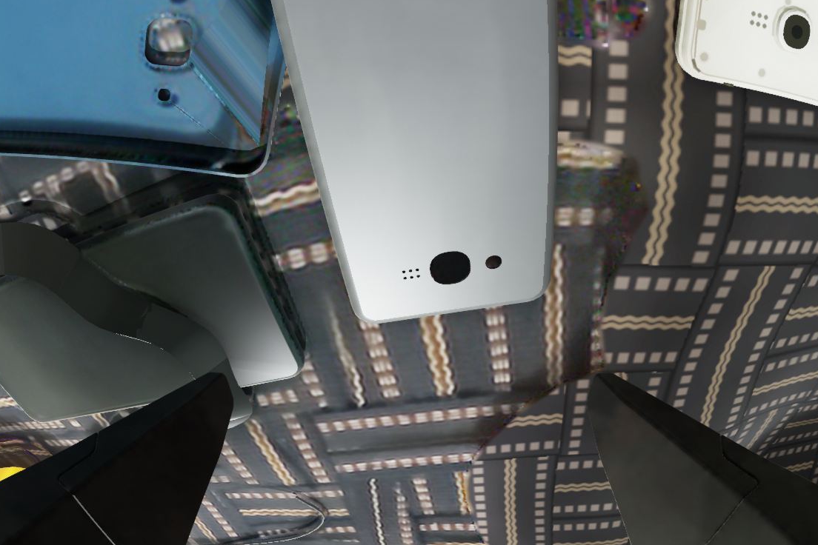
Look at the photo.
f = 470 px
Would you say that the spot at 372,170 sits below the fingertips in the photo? no
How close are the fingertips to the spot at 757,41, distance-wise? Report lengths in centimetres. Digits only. 13.7
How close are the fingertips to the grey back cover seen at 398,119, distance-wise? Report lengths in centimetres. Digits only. 7.2
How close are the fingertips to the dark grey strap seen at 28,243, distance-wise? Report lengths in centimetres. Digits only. 15.0
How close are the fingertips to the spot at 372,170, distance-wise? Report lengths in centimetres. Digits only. 6.5
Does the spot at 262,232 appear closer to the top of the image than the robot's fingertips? yes
